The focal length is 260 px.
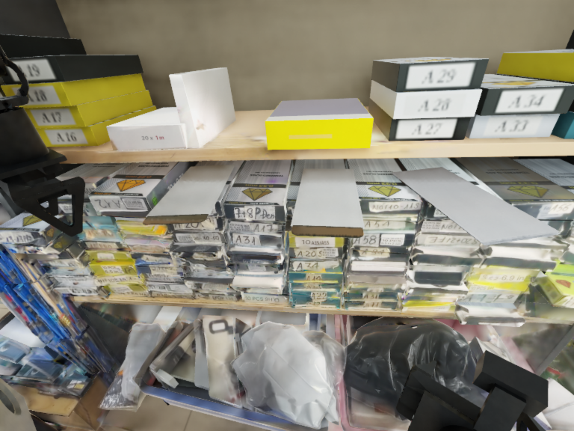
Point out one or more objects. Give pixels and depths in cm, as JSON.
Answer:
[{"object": "flat rectangular panel", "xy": [202, 181], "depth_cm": 44.7}, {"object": "yellow box", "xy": [296, 126], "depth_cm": 32.8}, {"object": "white plastic bag", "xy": [288, 375], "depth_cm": 53.7}, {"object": "white box", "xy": [143, 130], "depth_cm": 36.4}, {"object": "flat beige packet", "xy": [215, 352], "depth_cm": 64.3}, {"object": "stock box", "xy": [463, 100], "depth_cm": 31.1}]

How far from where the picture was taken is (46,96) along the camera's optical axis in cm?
36.3

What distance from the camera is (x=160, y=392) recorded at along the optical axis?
22.77 inches

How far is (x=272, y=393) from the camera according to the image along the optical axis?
529 millimetres

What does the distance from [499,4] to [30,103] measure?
31.38 inches

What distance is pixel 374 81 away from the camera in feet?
1.456

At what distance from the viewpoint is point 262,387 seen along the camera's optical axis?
1.800 ft

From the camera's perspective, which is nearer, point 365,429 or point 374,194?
point 374,194

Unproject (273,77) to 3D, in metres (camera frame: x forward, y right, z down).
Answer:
(0.578, -0.031, -0.308)

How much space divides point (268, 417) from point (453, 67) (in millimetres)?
663

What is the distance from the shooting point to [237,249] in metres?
0.449

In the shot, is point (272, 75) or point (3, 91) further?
point (272, 75)

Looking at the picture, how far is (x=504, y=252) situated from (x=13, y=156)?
0.651 meters

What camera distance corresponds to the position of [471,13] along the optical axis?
0.485m

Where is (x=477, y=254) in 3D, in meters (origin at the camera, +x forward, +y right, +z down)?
(0.398, 0.293, 0.060)

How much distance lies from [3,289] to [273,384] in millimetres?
590

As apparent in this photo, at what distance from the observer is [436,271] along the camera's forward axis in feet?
1.443

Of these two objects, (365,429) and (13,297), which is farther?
(13,297)
